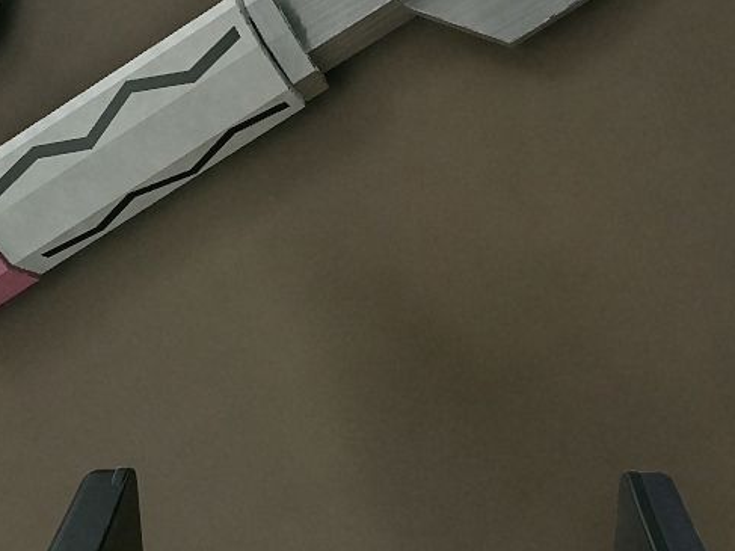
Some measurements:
[request] Estimate depth: the tool handle located at 169,89.
Options: 0.33 metres | 0.20 metres
[reply] 0.20 metres
[request] Estimate depth: the spot at 47,289.
Options: 0.45 metres | 0.23 metres
[reply] 0.23 metres
[request] Estimate depth: the spot at 18,509.
Options: 0.23 metres | 0.47 metres
[reply] 0.23 metres
[request] Estimate depth: the spot at 441,310.
Options: 0.84 metres | 0.42 metres | 0.21 metres | 0.10 metres
[reply] 0.21 metres
[request] Estimate depth: the spot at 728,138.
Options: 0.20 metres | 0.11 metres
[reply] 0.20 metres
[request] Estimate depth: the spot at 202,411.
Options: 0.10 metres | 0.22 metres
[reply] 0.22 metres
[request] Tell me how far into the scene the spot at 720,438 sits, measured from the camera.
Options: 0.33 metres | 0.10 metres | 0.19 metres
[reply] 0.19 metres
